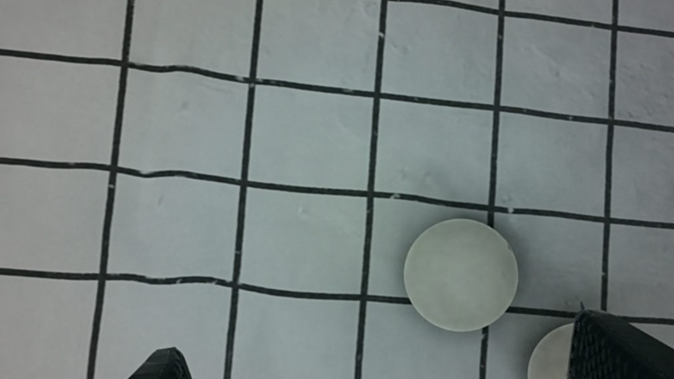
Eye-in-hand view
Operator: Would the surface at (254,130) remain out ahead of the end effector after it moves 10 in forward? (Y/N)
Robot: N
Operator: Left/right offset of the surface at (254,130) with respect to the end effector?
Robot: 0.034 m left
